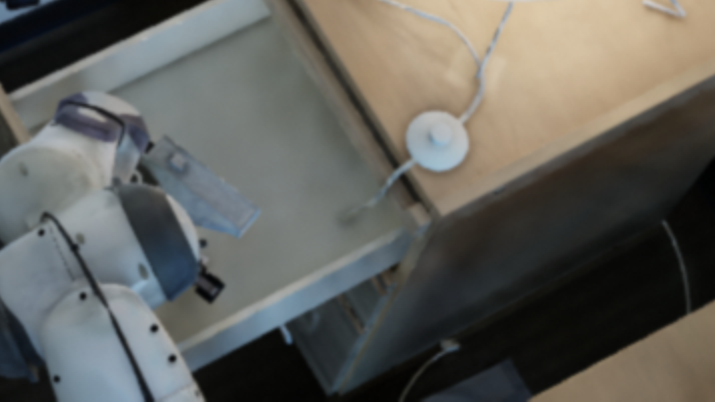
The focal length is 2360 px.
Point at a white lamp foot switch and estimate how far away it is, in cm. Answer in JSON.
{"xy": [445, 135], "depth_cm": 257.2}
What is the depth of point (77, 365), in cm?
190.1
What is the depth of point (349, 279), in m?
2.682
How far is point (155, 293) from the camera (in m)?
2.003
